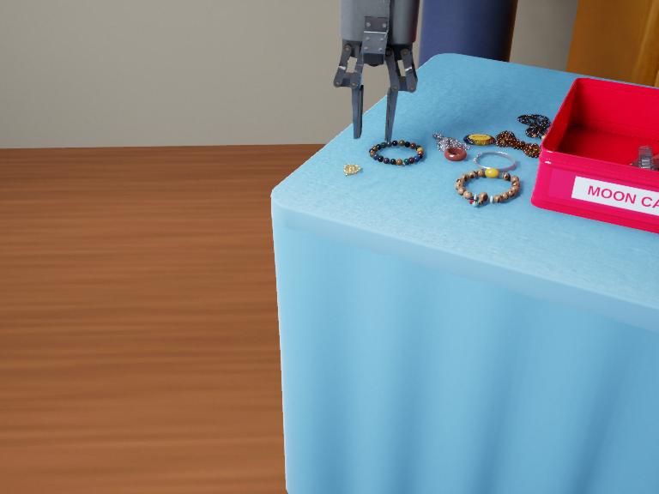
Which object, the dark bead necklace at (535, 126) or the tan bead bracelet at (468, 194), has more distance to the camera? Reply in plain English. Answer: Comparing the dark bead necklace at (535, 126) with the tan bead bracelet at (468, 194), the object at greater depth is the dark bead necklace.
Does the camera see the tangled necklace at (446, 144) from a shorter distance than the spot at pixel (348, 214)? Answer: no
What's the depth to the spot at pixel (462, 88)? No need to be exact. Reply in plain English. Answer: The distance from the camera to the spot at pixel (462, 88) is 116 centimeters.
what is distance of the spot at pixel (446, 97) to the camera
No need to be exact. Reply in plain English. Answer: The spot at pixel (446, 97) lies at roughly 113 centimeters from the camera.
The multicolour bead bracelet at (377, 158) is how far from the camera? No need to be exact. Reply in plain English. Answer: From the lens, the multicolour bead bracelet at (377, 158) is about 95 centimeters away.
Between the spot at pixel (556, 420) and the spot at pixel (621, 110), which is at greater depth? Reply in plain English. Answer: Measured from the camera, the farther of the spot at pixel (556, 420) and the spot at pixel (621, 110) is the spot at pixel (621, 110).
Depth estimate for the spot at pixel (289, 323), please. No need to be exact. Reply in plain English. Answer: The camera sees the spot at pixel (289, 323) at a depth of 95 centimeters.
